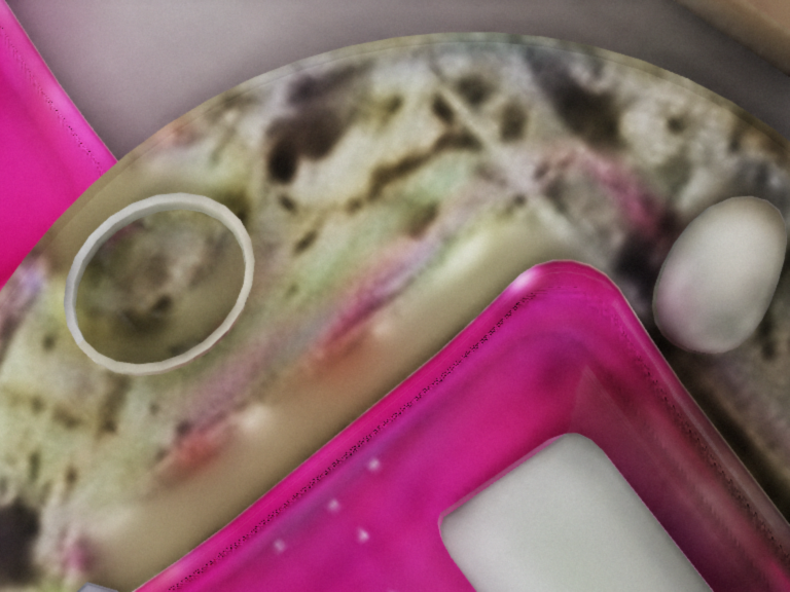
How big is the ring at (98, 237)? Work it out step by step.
Physical size: about 3.4 cm
Edge pixels: (88, 355), (231, 211)
Size in pixels = sqrt((231 - 88)^2 + (355 - 211)^2) = 203 px
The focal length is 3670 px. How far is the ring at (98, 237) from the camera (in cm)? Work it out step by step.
Depth = focal length * physical size / size in pixels = 3670 * 3.4 / 203 = 61.5 cm
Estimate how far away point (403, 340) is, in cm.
63.6
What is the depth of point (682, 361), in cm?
63.7
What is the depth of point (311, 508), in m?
0.624
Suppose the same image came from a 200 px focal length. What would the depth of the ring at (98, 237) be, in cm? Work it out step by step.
Depth = focal length * physical size / size in pixels = 200 * 3.4 / 203 = 3.3 cm
